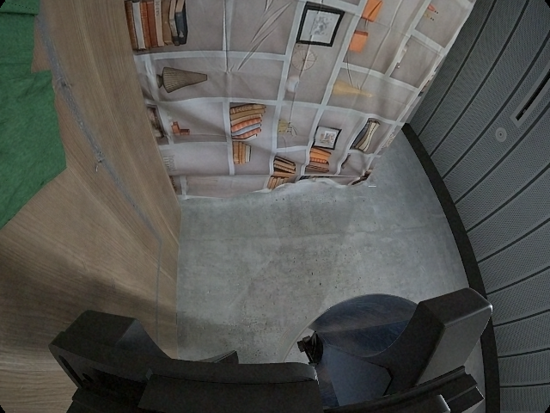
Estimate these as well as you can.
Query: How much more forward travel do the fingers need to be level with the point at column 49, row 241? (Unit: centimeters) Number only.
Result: 8.8
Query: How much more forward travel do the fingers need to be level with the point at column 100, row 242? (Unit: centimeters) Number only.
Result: 21.7
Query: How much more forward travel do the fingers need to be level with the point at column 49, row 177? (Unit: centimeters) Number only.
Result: 10.9
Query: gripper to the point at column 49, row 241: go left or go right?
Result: left
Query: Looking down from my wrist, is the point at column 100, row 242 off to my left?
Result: yes
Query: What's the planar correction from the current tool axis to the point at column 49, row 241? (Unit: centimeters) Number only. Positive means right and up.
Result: (-30.1, 3.2)
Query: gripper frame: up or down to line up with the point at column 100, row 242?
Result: down
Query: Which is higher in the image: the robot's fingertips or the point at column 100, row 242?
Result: the point at column 100, row 242
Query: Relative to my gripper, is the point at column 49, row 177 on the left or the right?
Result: left
